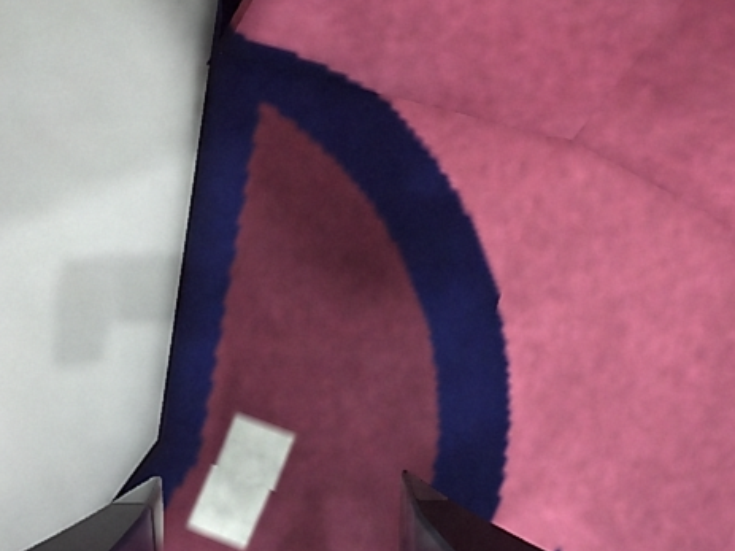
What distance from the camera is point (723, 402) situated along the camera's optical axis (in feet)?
0.621

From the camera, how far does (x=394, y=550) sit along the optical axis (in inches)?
7.31

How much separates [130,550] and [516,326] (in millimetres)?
91

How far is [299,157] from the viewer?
0.175 m

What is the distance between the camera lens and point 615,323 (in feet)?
0.607

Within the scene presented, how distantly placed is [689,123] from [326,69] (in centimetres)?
6.3

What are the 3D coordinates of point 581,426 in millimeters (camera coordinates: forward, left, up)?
(187, -39, -28)

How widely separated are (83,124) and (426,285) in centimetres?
6.9

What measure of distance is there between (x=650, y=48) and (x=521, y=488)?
8.2cm

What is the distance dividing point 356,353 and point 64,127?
0.067 m

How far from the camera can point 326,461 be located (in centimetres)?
18.2

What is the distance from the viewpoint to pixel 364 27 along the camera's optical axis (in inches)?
6.44

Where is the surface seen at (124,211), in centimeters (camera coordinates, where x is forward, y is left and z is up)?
(17.6, 4.4, 1.2)

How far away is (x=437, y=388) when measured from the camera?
0.183 metres

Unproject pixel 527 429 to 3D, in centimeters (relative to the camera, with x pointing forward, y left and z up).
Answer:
(18.6, -2.9, -2.8)

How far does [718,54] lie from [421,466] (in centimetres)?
8.7

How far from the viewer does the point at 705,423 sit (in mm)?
190

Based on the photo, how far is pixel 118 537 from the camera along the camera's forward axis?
11.1 cm
